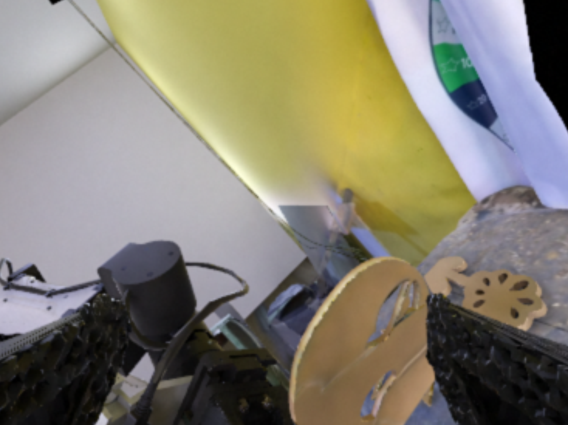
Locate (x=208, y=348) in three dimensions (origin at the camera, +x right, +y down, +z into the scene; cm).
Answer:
(-6.4, 11.3, 28.4)

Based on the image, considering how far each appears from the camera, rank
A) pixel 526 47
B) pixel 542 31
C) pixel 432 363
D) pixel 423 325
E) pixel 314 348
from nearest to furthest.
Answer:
pixel 542 31
pixel 432 363
pixel 314 348
pixel 423 325
pixel 526 47

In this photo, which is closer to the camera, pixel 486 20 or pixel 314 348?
pixel 314 348

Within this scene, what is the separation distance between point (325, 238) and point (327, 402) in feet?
6.319

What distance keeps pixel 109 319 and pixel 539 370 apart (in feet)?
0.318

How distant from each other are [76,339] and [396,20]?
1.991 ft

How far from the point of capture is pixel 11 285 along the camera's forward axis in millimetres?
414

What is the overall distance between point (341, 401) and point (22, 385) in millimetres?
152

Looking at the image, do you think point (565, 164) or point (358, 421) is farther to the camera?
point (565, 164)

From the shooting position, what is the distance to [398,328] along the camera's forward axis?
18.9 cm

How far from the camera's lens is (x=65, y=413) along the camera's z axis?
3.13 inches

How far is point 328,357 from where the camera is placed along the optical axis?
155mm

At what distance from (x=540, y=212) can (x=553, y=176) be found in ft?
0.234

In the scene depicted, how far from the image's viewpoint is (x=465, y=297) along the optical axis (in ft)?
1.528

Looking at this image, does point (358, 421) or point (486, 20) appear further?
point (486, 20)

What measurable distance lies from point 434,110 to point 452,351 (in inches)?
22.45

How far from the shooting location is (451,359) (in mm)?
91

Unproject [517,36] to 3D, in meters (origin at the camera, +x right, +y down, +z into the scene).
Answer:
(0.267, -0.204, 0.374)

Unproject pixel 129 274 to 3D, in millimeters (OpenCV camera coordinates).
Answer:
(-124, 48, 262)

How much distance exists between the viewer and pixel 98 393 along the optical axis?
0.287 feet

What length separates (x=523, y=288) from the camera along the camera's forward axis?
42.7 centimetres

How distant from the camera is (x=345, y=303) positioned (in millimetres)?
148

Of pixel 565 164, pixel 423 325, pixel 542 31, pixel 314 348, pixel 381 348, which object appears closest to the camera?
pixel 542 31
